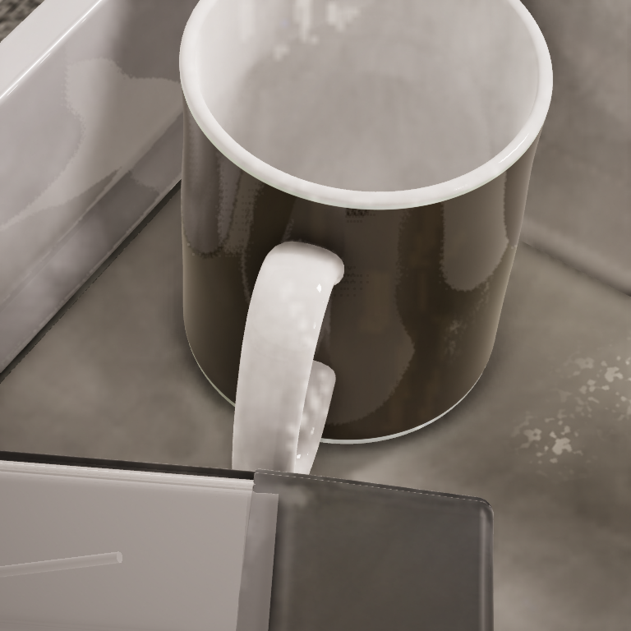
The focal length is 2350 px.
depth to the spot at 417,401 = 24 in
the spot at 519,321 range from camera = 25 in
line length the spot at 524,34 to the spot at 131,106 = 5 in
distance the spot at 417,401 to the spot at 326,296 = 3 in
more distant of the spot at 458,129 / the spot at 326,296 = The spot at 458,129
